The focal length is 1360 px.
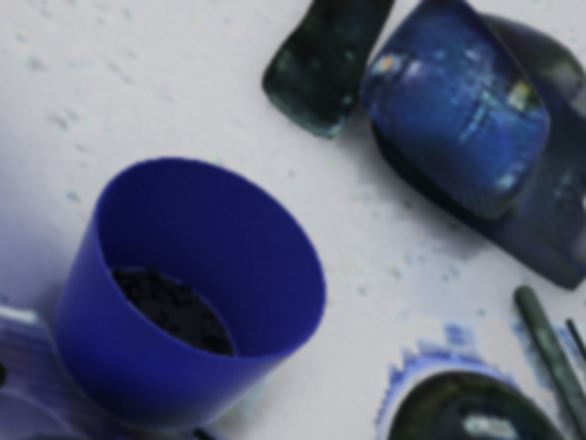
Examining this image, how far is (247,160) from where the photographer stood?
0.46 meters

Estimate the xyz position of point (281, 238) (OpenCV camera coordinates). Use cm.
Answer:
(-0.3, 0.5, 38.5)

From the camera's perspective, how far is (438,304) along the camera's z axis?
0.46 meters

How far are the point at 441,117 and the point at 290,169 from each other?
0.177ft

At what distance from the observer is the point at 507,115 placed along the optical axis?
46.8cm

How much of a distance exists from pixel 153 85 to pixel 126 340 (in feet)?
0.46

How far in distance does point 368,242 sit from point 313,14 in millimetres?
99

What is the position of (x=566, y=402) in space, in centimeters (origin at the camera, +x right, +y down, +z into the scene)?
(9.2, 6.1, 45.2)

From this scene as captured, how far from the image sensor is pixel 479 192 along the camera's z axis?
45.8cm

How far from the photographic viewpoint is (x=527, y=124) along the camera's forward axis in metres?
0.47

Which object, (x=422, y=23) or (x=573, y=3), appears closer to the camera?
(x=422, y=23)

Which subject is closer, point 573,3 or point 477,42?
point 477,42

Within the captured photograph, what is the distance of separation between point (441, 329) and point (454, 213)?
5.5cm

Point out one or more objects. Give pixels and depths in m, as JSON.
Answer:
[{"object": "blue cup", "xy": [190, 281], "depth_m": 0.406}]

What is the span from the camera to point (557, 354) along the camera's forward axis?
45.8 centimetres

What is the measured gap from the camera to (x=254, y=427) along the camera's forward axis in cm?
38.9

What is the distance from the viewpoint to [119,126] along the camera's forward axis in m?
0.44
